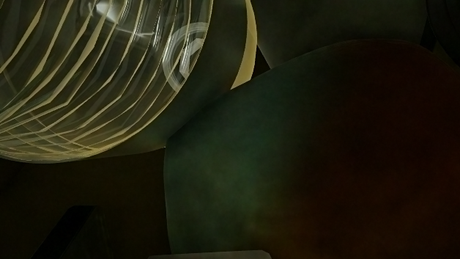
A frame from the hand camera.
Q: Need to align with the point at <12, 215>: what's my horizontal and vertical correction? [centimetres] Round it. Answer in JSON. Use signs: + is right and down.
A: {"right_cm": -8, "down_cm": 1}
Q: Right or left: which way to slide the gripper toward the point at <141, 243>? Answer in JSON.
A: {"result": "left"}
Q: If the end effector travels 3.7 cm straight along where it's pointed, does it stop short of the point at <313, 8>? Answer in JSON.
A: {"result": false}
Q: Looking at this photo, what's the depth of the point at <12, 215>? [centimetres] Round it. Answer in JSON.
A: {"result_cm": 14}
